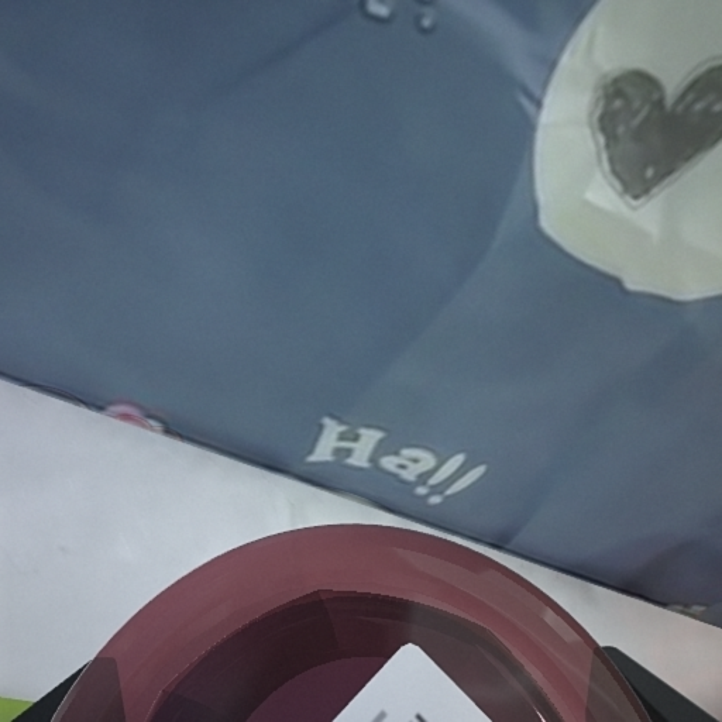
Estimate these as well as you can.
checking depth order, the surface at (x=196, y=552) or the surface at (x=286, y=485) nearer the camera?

Comparing how far the surface at (x=196, y=552) and the surface at (x=286, y=485) are from the camera, the nearer is the surface at (x=196, y=552).

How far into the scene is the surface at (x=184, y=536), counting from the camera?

The camera is separated from the surface at (x=184, y=536) by 32.3 centimetres.

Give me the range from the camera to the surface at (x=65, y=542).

The distance from the camera to the surface at (x=65, y=542) is 28.9 centimetres.

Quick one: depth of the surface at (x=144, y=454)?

From the viewpoint of this photo, the surface at (x=144, y=454) is 34.3 centimetres away.

